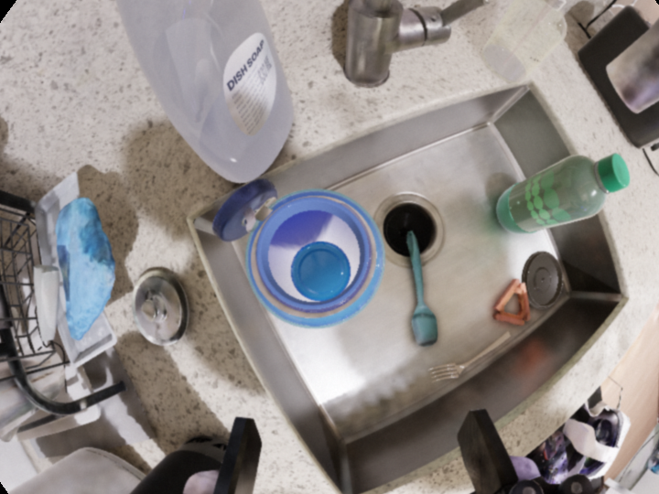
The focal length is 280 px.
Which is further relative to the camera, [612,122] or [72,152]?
[612,122]

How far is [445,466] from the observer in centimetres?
24.1

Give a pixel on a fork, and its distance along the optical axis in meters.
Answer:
(459, 369), 0.396 meters

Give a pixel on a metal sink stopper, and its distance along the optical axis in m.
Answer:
(165, 299), 0.254 m

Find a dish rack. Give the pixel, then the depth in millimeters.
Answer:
(79, 390), 214 millimeters

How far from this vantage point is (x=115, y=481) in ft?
0.591

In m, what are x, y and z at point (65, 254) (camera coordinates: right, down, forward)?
(-0.242, 0.005, 0.176)

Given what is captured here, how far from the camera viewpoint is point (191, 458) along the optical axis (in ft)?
0.616

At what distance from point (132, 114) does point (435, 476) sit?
544 millimetres

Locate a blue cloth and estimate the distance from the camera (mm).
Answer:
[80, 248], 181 mm

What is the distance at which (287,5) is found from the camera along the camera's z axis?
20.3 centimetres

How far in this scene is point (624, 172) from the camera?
18.2 cm

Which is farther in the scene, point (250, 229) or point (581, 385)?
point (581, 385)

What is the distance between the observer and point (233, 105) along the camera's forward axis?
6.56 inches

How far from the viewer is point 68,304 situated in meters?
0.179

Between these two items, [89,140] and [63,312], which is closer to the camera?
[63,312]

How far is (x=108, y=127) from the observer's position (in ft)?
0.735

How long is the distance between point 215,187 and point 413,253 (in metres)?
0.295

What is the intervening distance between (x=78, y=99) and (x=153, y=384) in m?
0.316

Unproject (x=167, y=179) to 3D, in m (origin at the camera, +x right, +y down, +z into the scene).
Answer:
(-0.188, -0.078, 0.281)

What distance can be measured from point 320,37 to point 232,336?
1.138 feet

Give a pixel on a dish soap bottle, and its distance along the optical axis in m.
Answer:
[239,71], 0.150 m
